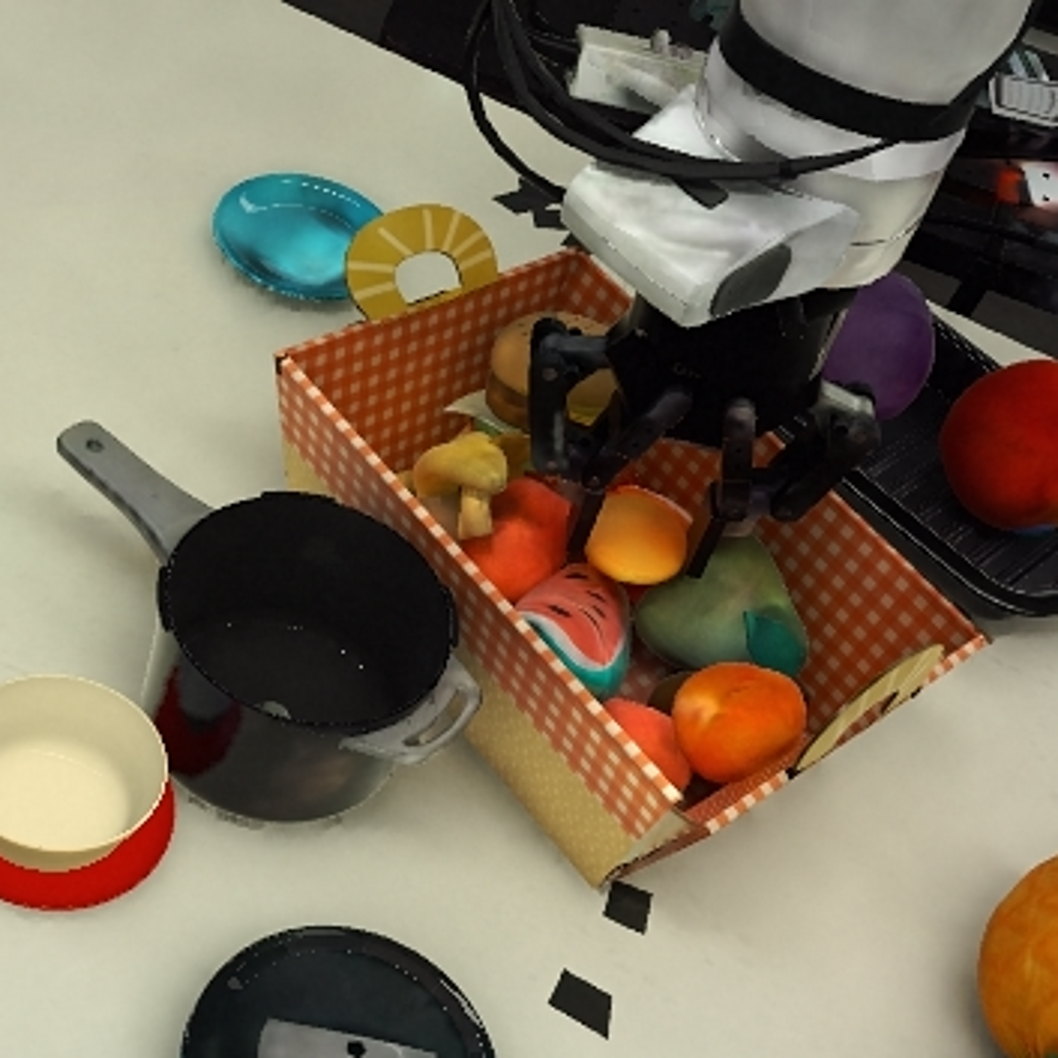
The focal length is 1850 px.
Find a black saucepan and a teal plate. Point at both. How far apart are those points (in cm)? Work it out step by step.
Black saucepan: at (337, 642), depth ≈ 79.5 cm
Teal plate: at (298, 229), depth ≈ 97.6 cm
Difference in the image plane ≈ 21.3 cm
Depth difference = 97.6 − 79.5 = 18.1 cm
Distance = √(difference in the image plane² + depth difference²) = √(21.3² + 18.1²) = 28.0 cm
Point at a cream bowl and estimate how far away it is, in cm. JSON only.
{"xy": [46, 753], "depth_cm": 72.6}
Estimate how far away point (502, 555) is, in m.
0.799
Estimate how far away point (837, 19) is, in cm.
55.2
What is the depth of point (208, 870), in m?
0.719
